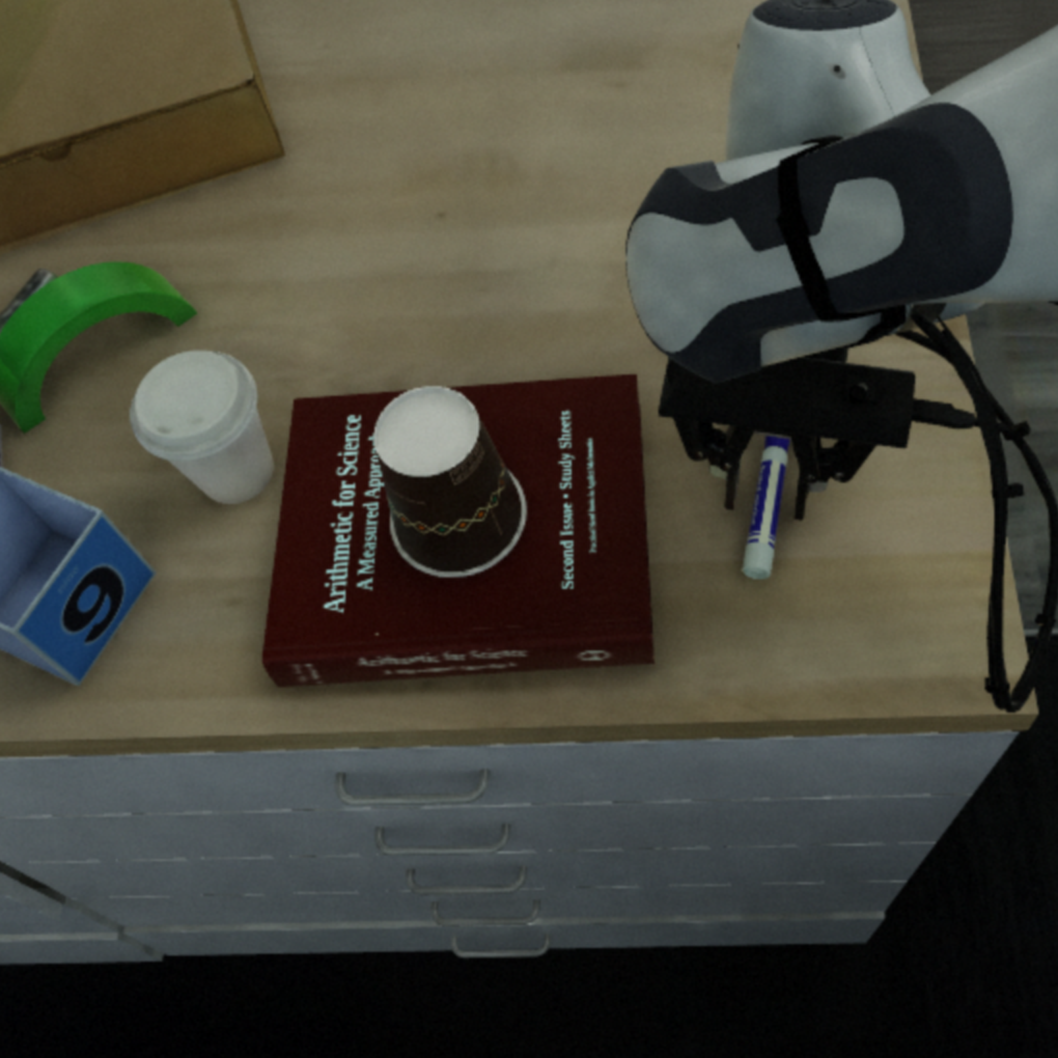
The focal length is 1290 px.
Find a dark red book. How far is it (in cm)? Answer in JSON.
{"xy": [564, 541], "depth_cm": 82.4}
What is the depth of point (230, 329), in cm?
98.2
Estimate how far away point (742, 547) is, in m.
0.857
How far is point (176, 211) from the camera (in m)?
1.050
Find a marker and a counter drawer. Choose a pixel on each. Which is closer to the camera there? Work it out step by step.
Marker: pixel (761, 555), depth: about 83.3 cm
Counter drawer: pixel (423, 879), depth: about 117.0 cm
Compare the depths: 83.3 < 117.0
Closer: marker
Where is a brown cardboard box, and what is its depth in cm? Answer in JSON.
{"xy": [14, 64], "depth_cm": 102.9}
